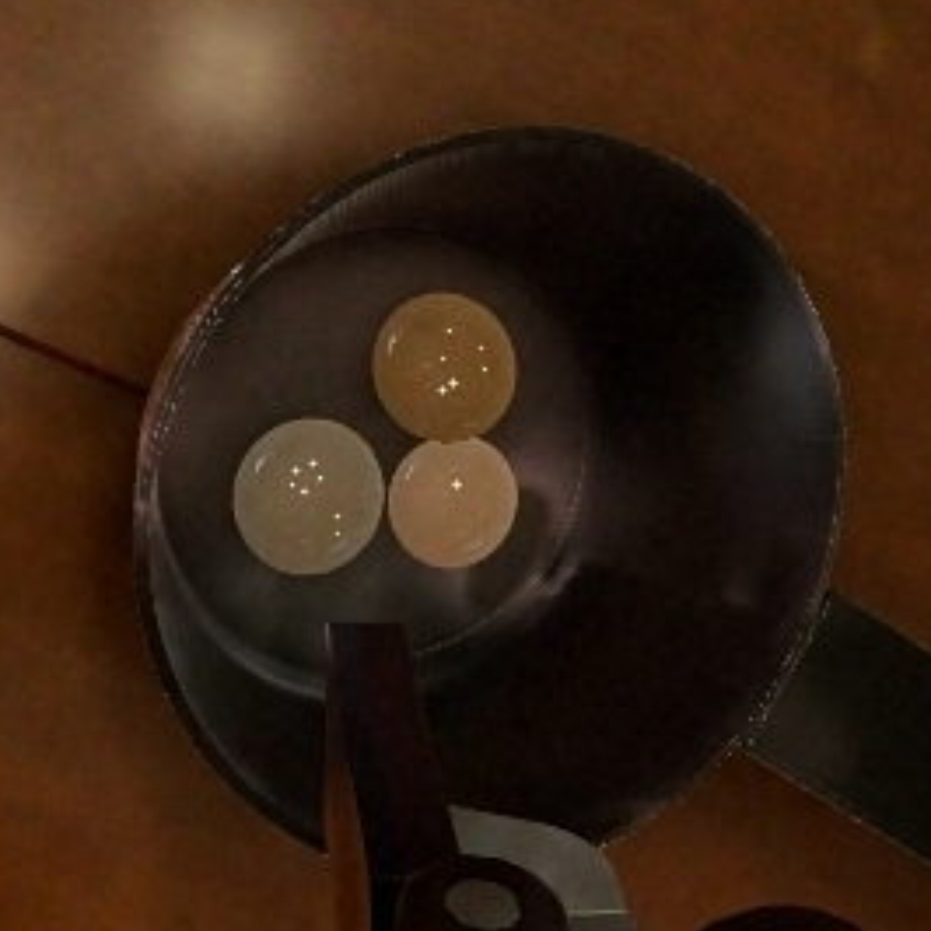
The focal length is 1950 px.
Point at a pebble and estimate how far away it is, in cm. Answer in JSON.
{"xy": [453, 337], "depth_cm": 25.5}
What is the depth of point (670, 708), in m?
0.240
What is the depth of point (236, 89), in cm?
25.9
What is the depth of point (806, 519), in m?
0.240
